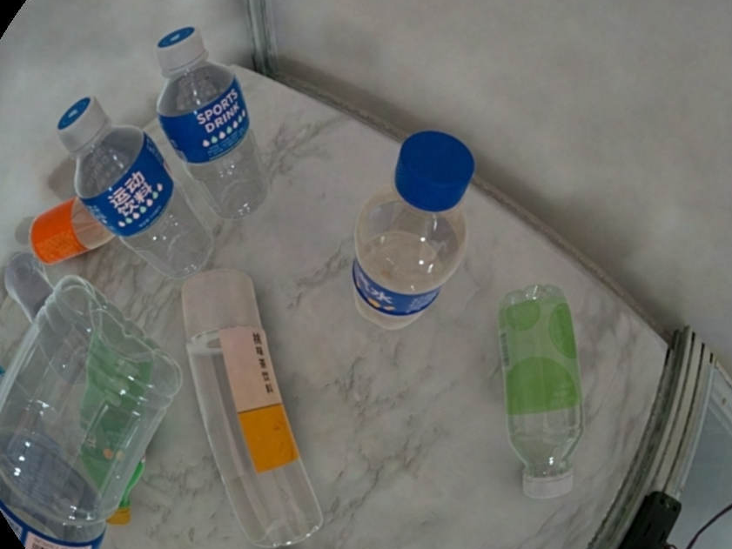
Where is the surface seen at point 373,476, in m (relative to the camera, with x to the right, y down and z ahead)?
(0.003, 0.151, 0.205)

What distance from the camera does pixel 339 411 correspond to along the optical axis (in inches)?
8.78

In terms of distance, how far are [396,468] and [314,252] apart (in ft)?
0.613

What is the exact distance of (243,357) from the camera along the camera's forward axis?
7.26 inches

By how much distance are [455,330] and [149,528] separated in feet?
1.085

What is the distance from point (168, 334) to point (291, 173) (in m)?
0.190

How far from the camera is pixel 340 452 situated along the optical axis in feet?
0.693

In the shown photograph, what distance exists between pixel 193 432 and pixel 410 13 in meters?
0.430

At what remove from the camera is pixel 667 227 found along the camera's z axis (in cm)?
21.9

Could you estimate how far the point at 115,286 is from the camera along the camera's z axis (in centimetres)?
24.9

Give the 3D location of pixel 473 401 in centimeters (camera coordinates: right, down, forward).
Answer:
(8.4, 10.1, 22.8)

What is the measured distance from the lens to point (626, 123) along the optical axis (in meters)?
0.188

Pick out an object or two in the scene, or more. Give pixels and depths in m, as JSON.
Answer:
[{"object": "clear plastic container", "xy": [107, 405], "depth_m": 0.068}, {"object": "clear plastic bottle", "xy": [285, 513], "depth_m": 0.148}]

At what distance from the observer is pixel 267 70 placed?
41.6 centimetres

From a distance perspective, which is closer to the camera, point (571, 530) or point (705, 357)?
point (571, 530)

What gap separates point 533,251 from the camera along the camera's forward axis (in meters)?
0.280

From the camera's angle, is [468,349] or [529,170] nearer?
[468,349]

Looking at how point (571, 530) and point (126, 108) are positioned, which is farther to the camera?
point (126, 108)
